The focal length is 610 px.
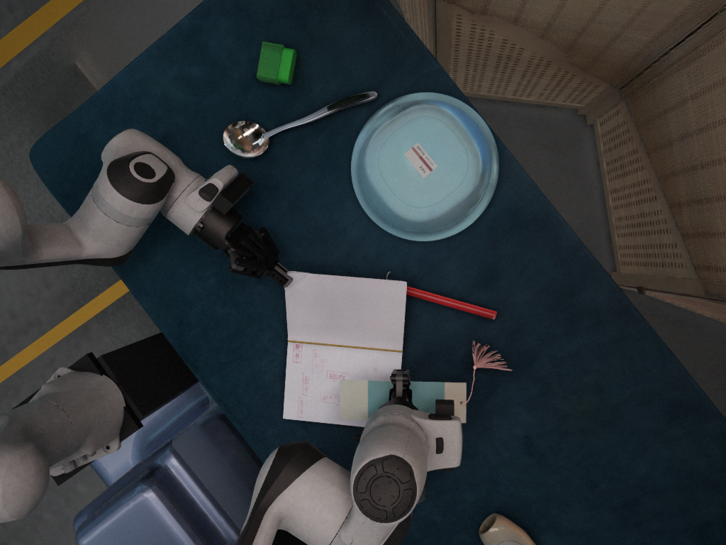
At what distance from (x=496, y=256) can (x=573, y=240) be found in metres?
0.130

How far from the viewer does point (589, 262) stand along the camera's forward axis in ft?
3.400

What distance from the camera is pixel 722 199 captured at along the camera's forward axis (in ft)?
3.533

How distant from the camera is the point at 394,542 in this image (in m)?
0.708

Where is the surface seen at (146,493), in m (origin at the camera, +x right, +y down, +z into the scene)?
(-0.400, 0.408, 1.135)

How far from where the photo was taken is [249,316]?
1114mm

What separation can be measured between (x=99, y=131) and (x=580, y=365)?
0.951 m

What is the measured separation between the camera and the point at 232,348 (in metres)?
1.122

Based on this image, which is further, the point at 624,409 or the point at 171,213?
the point at 624,409

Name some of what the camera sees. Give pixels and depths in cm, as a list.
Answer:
- green block (282,64): 104.4 cm
- bookmark (424,392): 99.2 cm

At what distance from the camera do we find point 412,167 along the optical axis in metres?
0.974

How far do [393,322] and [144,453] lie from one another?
0.932 m

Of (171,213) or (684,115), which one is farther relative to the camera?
(684,115)

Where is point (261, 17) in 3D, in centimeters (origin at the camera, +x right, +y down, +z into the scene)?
(-17.6, -44.5, 107.1)

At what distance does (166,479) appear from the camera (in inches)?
46.45

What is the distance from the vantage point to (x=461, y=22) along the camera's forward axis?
4.107 feet

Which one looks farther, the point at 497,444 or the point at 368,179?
the point at 497,444

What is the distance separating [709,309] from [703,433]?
0.538 m
